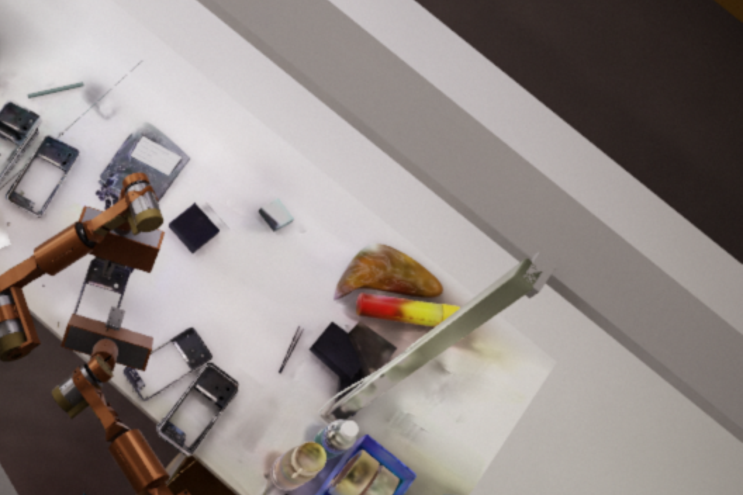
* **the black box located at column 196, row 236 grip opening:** 0.08 metres
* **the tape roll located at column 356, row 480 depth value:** 2.18 metres
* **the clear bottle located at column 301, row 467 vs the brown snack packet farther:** The brown snack packet
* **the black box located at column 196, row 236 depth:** 2.36 metres
